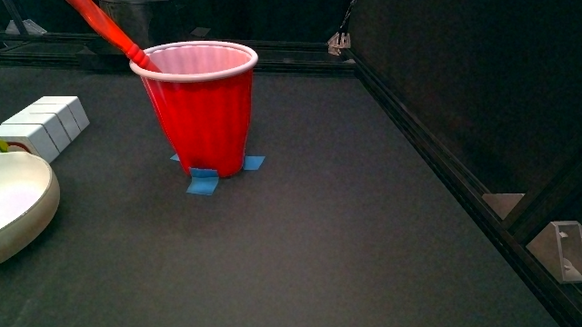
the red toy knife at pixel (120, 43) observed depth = 0.184 metres
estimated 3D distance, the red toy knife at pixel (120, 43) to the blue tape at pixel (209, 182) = 0.132 metres
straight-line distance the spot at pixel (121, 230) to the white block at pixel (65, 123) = 0.170 metres
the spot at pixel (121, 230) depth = 0.206 metres
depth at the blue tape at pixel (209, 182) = 0.254 metres
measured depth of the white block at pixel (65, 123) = 0.285 metres
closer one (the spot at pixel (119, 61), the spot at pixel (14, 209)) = The spot at pixel (14, 209)
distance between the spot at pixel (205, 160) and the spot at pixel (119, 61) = 0.358 metres
